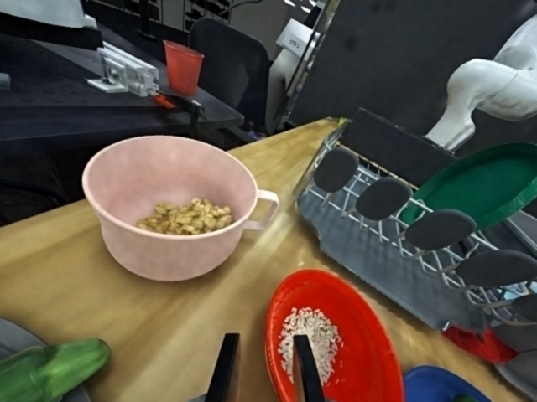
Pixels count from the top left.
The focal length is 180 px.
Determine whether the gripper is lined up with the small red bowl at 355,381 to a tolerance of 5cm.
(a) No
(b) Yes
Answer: a
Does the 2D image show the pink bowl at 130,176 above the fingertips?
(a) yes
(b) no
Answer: a
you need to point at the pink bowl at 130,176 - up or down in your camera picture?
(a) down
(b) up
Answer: b
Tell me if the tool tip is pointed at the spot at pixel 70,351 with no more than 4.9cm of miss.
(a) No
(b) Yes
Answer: a
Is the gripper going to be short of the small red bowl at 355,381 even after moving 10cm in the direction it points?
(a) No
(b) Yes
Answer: a
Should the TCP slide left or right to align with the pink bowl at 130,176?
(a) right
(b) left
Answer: b
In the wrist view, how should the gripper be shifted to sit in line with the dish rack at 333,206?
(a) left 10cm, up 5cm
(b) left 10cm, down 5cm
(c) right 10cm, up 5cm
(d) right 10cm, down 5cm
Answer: c
